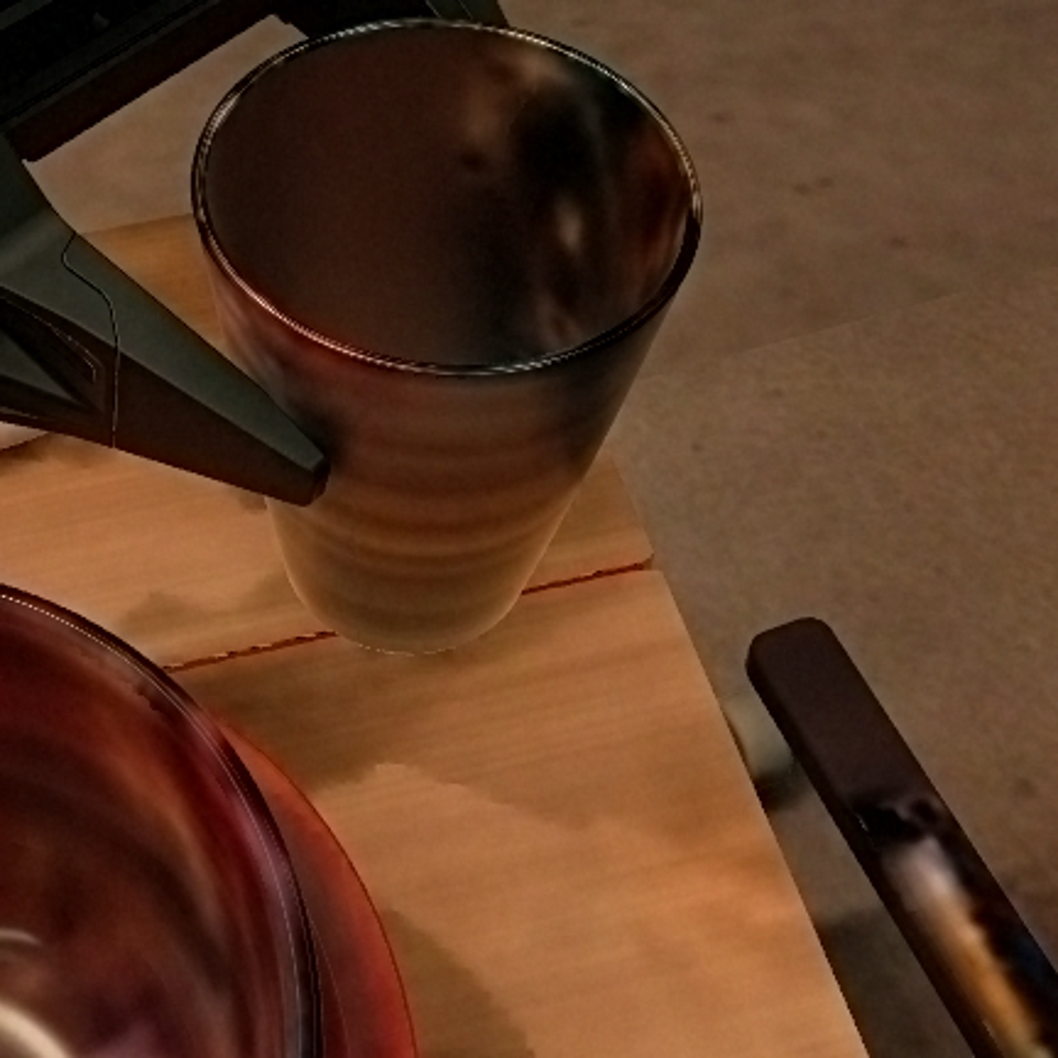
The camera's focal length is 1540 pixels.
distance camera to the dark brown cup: 207mm
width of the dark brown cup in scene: 69mm
